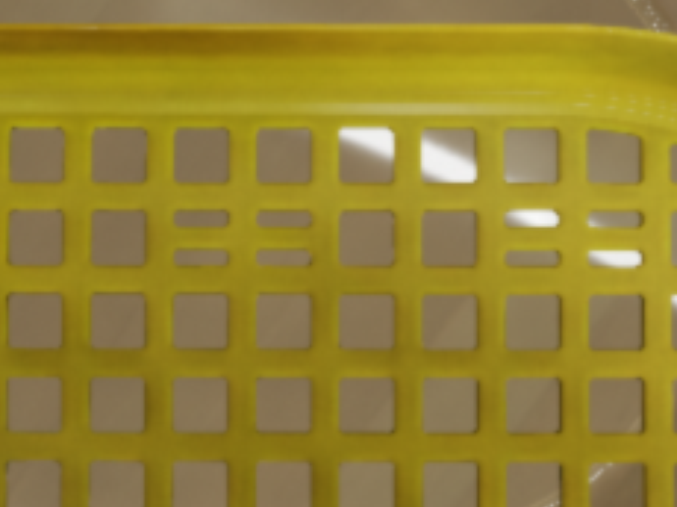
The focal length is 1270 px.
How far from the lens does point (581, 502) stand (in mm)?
169

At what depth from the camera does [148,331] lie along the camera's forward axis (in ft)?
0.541

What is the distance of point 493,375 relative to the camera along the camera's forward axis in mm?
168

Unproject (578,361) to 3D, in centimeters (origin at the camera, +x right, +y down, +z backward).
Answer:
(3.1, 1.4, -16.8)

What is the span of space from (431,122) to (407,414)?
0.038m

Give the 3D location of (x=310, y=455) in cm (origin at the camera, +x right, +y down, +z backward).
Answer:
(-0.4, 2.6, -16.7)

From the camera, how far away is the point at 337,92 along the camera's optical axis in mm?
166

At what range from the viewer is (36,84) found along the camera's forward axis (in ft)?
0.534

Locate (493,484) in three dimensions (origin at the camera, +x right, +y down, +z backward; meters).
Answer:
(0.020, 0.030, -0.168)

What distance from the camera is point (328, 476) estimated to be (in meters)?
0.167

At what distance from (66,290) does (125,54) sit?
0.032 metres

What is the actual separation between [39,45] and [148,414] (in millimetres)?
49

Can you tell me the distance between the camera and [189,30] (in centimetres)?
15.2

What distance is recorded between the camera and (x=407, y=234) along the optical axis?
0.167 m

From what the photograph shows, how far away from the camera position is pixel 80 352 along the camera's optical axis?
165mm

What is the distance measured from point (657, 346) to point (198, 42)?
7.1 centimetres
